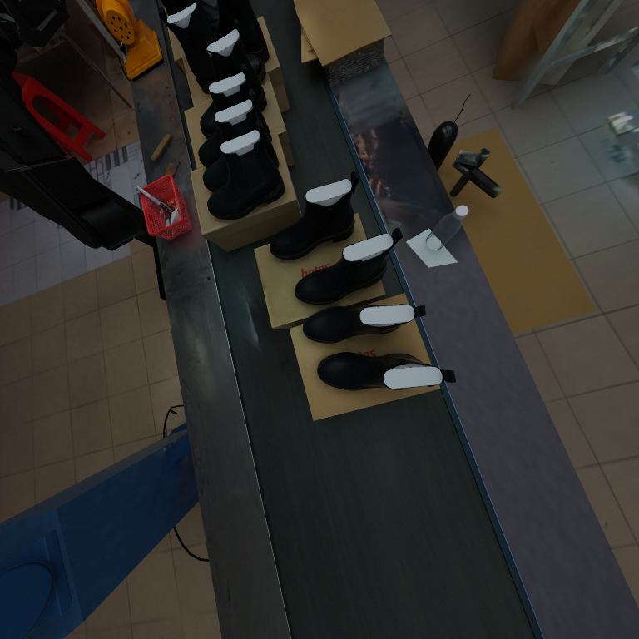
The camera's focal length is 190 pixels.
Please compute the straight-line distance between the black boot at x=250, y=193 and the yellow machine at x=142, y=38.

Approx. 1.113 meters

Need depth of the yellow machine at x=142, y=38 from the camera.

Approx. 0.850 meters

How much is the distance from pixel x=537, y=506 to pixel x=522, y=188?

Approx. 1.108 meters

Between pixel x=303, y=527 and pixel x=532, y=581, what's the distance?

Approx. 0.607 meters

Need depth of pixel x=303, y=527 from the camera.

Approx. 0.591 meters

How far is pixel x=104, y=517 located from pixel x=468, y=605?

Approx. 1.300 meters

